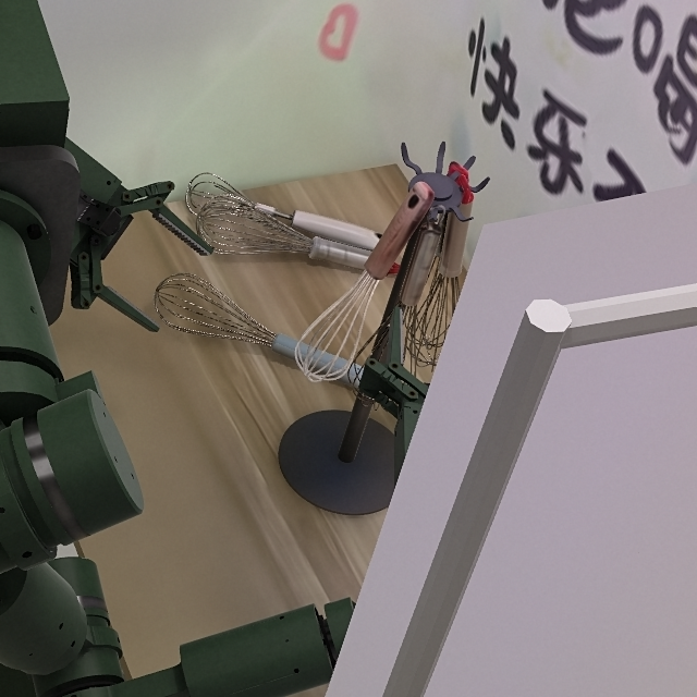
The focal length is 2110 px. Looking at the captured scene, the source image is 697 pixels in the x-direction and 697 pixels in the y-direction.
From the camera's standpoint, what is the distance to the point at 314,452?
2.219m

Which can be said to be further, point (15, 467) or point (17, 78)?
point (17, 78)

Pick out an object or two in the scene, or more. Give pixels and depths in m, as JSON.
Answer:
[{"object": "light blue handled whisk", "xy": [281, 343], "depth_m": 2.293}, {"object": "beige handled whisk", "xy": [450, 264], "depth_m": 2.006}, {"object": "white wire whisk", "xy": [382, 249], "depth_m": 1.943}, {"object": "silver handled whisk", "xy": [315, 248], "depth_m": 2.405}, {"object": "white handled whisk", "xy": [327, 225], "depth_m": 2.440}]

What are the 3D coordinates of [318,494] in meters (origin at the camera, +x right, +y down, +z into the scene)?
(-0.031, 0.151, 2.185)

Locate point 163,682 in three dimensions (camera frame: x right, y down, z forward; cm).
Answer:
(-14.1, 25.6, 162.0)

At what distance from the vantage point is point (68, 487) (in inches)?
52.30

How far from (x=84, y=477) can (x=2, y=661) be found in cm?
27.0

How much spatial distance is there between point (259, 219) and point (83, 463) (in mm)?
1118

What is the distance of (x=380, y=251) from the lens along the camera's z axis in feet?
6.380

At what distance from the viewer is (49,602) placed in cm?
149.5

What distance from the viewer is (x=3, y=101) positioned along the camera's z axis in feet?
4.814

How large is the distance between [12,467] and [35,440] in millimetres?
22

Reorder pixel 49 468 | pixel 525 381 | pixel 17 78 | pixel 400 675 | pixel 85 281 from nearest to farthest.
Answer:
pixel 525 381 → pixel 400 675 → pixel 49 468 → pixel 17 78 → pixel 85 281

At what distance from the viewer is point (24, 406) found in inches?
54.47

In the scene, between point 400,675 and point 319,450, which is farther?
point 319,450

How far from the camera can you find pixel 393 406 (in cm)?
183.6

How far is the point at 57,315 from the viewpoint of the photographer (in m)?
1.585

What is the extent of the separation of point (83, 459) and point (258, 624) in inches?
13.66
